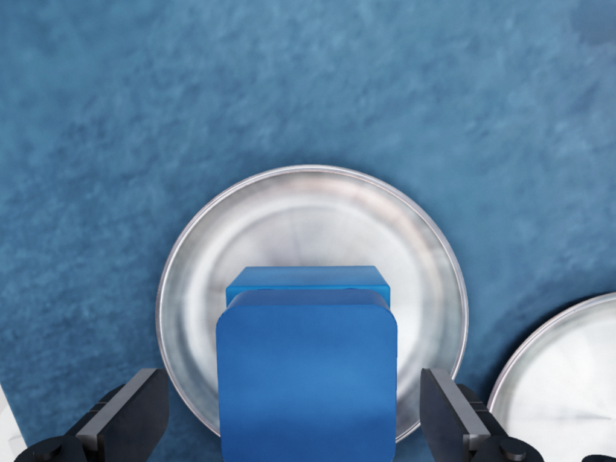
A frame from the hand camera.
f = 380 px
Q1. For this photo, is the spot at (418, 92) or the blue building block located at (304, 343) closer to the camera?
A: the spot at (418, 92) B: the blue building block located at (304, 343)
A1. B

Q2. Tell me the distance from the viewpoint to the spot at (455, 296).
A: 16.8 centimeters B: 25.7 centimeters C: 39.2 centimeters
A2. A

Q3. please estimate depth for the spot at (38, 163)
A: 31.9 centimeters B: 10.0 centimeters C: 17.9 centimeters
A3. C

